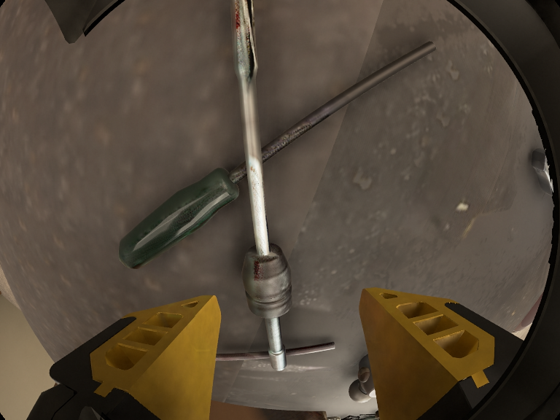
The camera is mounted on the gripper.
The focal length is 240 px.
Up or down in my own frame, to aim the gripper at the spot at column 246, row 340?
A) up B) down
B
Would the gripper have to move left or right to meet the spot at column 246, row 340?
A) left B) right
A
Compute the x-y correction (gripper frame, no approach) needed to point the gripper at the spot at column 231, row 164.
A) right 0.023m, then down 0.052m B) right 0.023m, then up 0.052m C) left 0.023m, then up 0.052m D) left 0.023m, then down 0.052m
C
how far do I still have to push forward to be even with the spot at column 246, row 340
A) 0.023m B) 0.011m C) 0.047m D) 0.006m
A
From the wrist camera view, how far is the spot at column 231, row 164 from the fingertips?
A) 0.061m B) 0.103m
A
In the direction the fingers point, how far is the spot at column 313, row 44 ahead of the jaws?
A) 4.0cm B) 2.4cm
B
